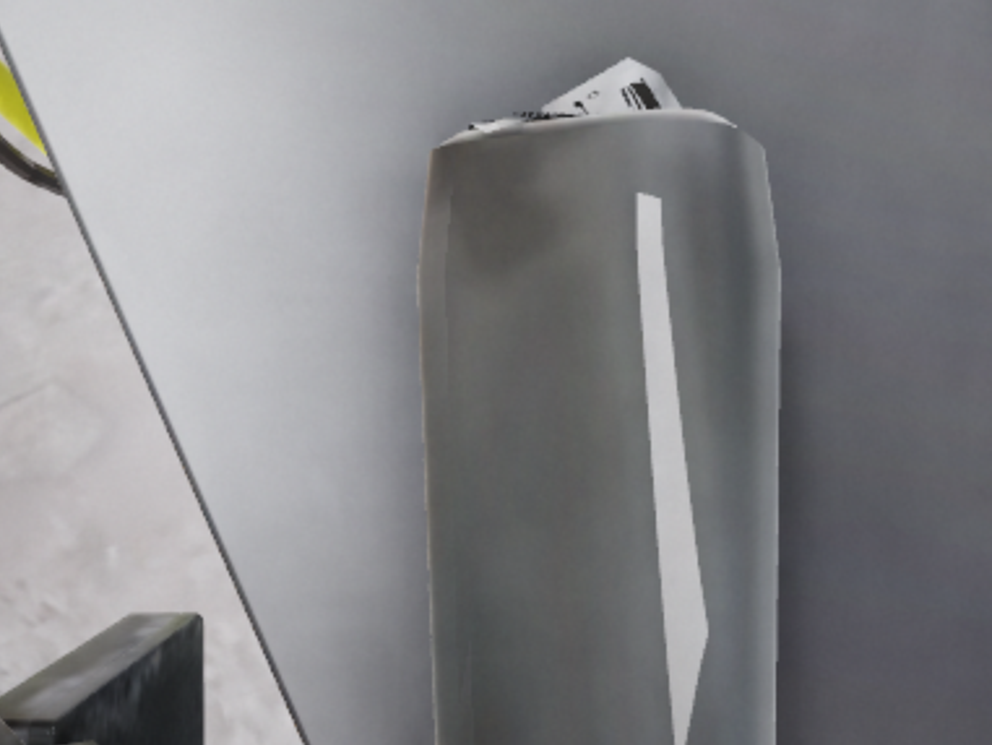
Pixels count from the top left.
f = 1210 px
point (563, 293) alignment move from the tool axis:
left: 0.00 m, up: 0.04 m
three-part gripper move to point (498, 571):
left: 0.01 m, up: 0.01 m, forward: 0.02 m
point (563, 293) depth estimate:
0.15 m
